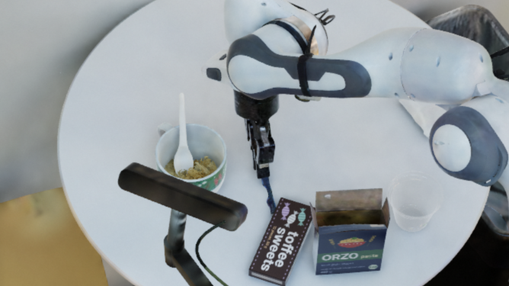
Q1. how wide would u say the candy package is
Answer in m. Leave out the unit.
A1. 0.07

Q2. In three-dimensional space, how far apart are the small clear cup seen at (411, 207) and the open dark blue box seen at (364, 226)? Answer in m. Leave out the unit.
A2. 0.21

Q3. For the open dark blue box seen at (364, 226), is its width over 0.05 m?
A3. Yes

